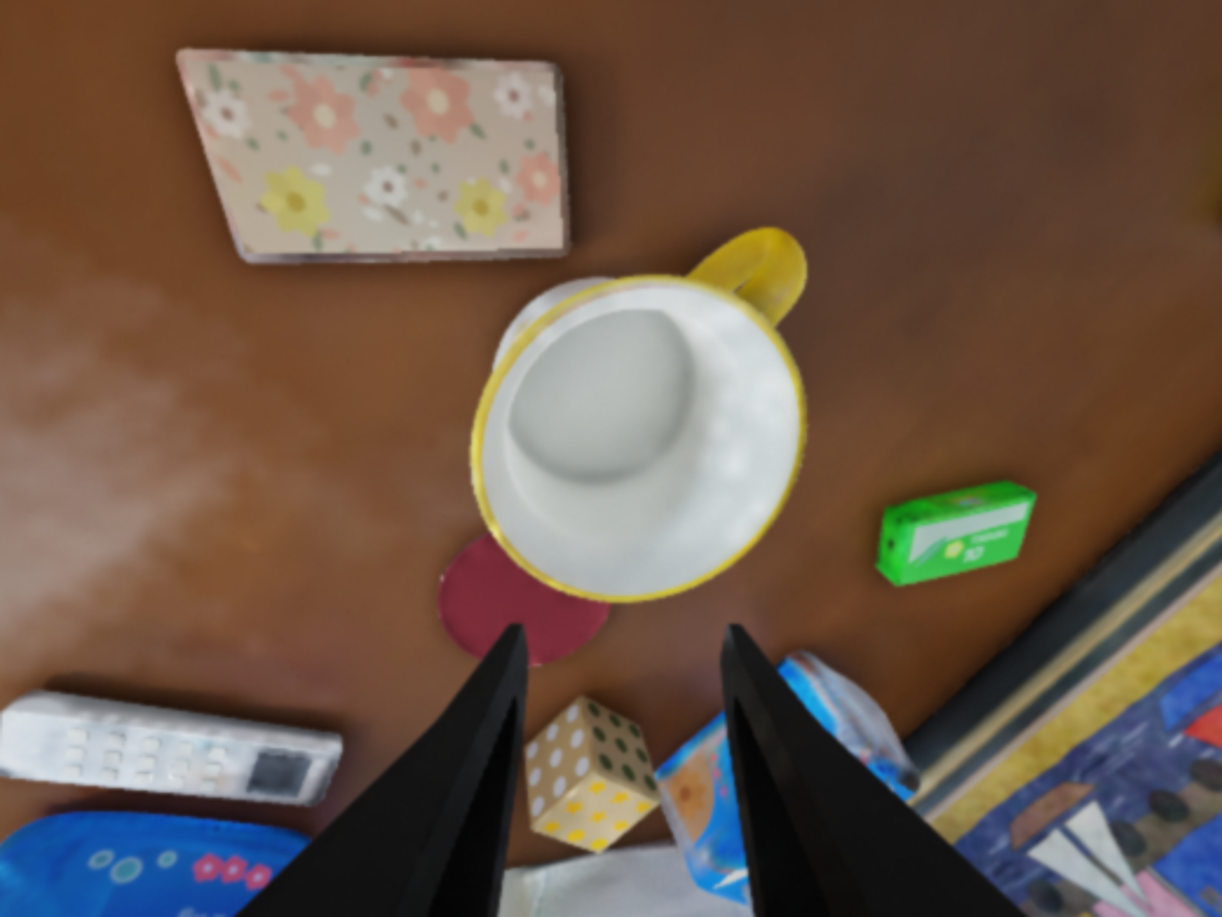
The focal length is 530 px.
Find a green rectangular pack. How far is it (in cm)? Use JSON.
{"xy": [927, 531], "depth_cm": 28.9}
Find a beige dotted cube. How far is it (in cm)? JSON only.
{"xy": [573, 765], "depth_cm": 28.4}
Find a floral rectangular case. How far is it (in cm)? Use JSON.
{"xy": [413, 170], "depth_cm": 16.7}
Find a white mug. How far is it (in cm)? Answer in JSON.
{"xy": [667, 491], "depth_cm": 22.0}
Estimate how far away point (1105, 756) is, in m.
0.333
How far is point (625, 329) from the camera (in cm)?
21.8
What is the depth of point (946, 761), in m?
0.386
